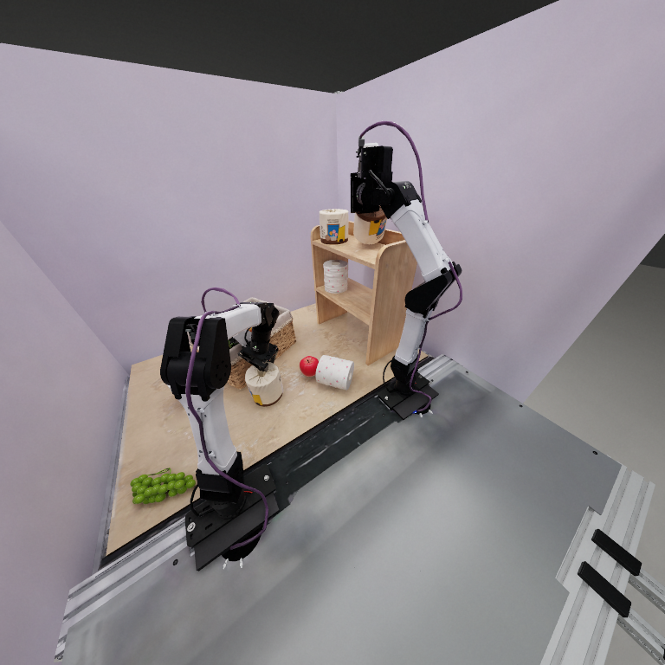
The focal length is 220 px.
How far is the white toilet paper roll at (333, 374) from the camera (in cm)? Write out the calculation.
True size: about 10.7 cm
Endpoints: (331, 386), (338, 357)
Apparent size = sqrt((338 - 331)^2 + (386 - 357)^2) = 30 px
Distance = focal length * true size / apparent size = 220 * 10.7 / 30 = 78.5 cm
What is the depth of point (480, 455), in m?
0.618
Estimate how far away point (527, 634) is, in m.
0.381
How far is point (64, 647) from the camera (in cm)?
38.3
